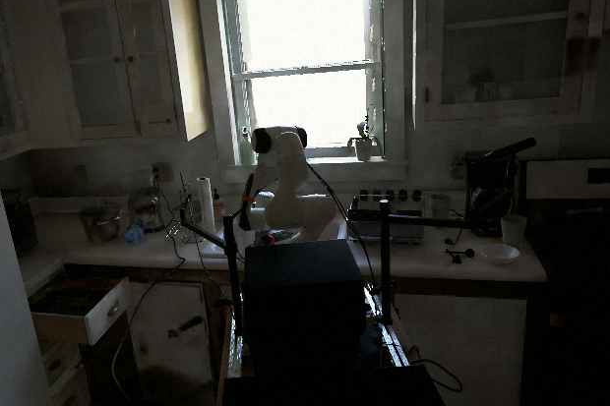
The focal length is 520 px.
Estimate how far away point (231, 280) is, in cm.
166.2
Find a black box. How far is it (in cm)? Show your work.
Location: (320, 278)
Endpoints: (243, 292), (363, 283)
Size in pixels = √((363 - 243)² + (292 - 283)²) = 120 px
True size ≈ 30.9 cm
Distance = focal length · true size / size in pixels = 520 · 30.9 / 120 = 133.9 cm
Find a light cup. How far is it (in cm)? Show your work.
Location: (514, 238)
Endpoints: (508, 245), (514, 215)
Size in pixels = √((514 - 508)² + (245 - 215)²) = 31 px
True size ≈ 12.6 cm
Distance = focal length · true size / size in pixels = 520 · 12.6 / 31 = 211.4 cm
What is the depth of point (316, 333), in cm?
136.1
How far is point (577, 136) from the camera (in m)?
2.229
